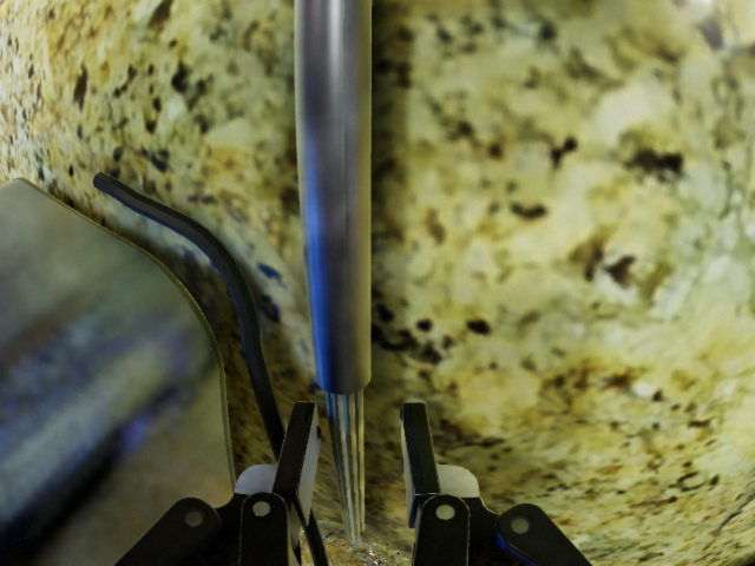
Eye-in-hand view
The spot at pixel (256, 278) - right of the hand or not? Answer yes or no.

no

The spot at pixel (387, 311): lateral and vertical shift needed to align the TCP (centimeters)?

The offset is 0.9 cm right and 4.0 cm up.

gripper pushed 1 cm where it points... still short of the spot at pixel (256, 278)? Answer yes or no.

yes

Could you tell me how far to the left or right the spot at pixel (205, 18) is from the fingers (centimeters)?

About 4.5 cm left, I think.

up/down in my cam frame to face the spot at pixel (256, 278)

Up from the camera's view.

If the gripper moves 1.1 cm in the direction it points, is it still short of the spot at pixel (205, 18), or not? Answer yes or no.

yes

